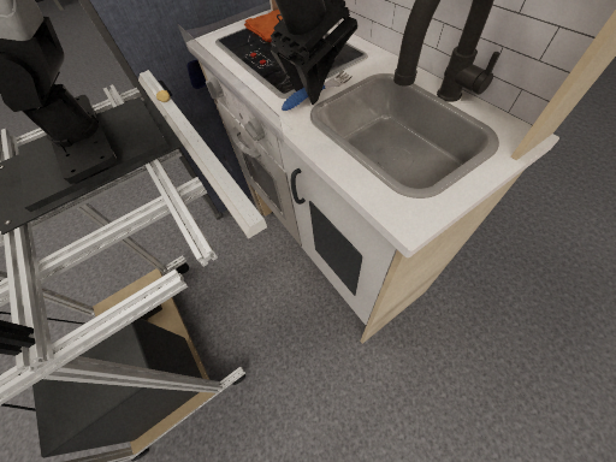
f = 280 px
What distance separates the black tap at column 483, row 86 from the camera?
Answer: ~387 millimeters.
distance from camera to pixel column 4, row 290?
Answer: ~343 millimeters.
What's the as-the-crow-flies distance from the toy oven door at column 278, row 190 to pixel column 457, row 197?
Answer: ~420 millimeters.
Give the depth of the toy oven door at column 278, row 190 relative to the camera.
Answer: ~669 millimeters.
